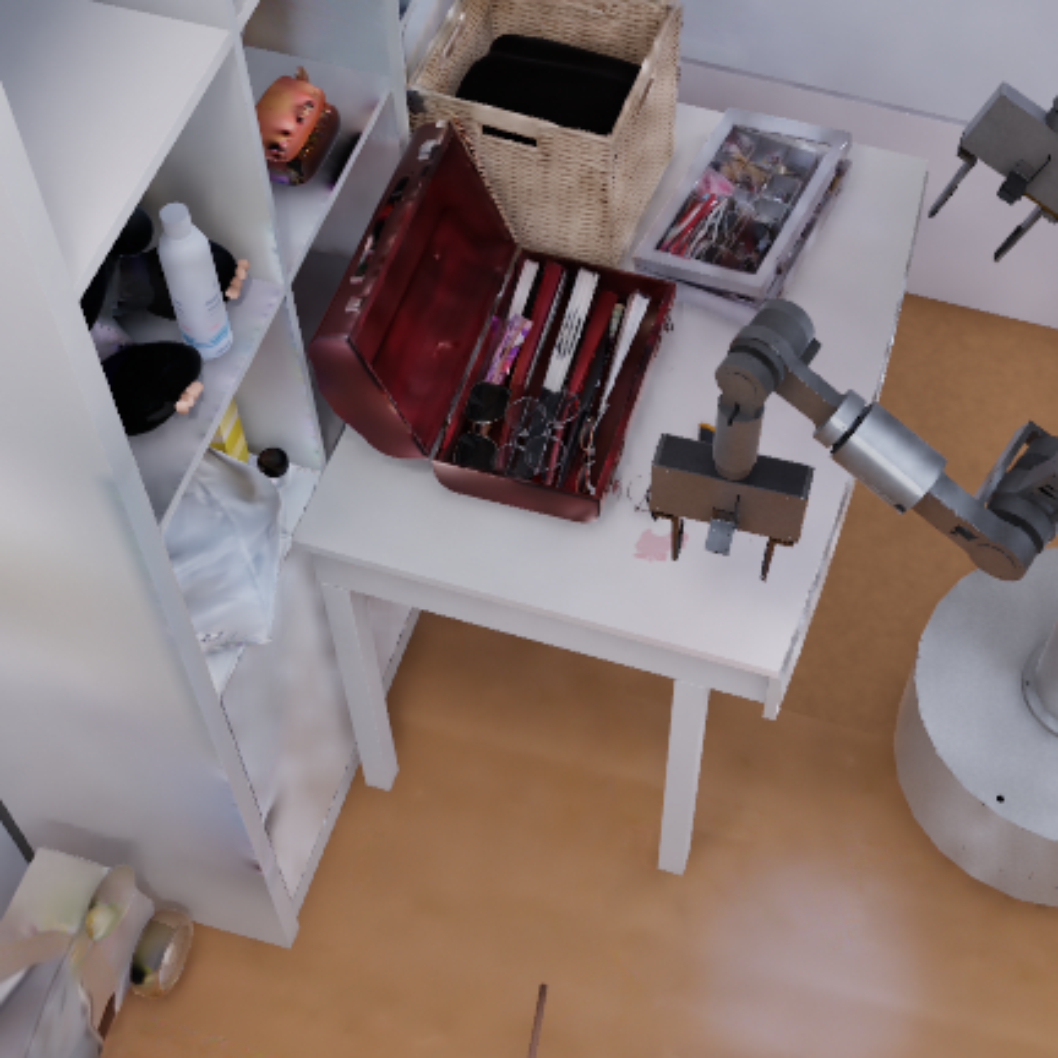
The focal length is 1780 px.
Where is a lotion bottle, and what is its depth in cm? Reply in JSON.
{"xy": [199, 268], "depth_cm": 180.6}
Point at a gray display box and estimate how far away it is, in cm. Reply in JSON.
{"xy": [777, 175], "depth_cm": 249.7}
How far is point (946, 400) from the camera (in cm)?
330.4
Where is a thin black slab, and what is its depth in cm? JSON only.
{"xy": [591, 385], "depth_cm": 234.0}
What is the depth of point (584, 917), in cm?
272.3
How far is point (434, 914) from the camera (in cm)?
271.8
